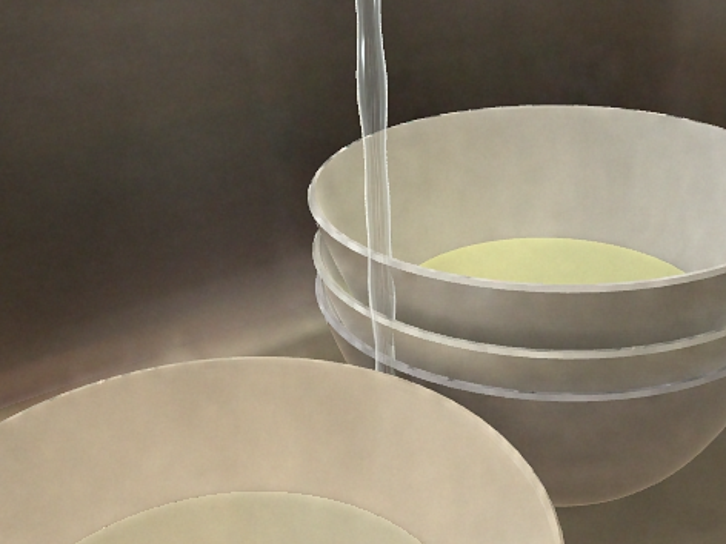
[request] Is it the bowl at (543, 361) or pixel (9, 252) that's farther from the camera? Tell me briefly.
[reply] Pixel (9, 252) is the farther one.
[request] Depth reading at pixel (439, 248) in inches? Tell me briefly.
[reply] Depth: 12.0 inches.
[request] farther from camera: pixel (523, 429) than pixel (182, 281)?
[reply] No.
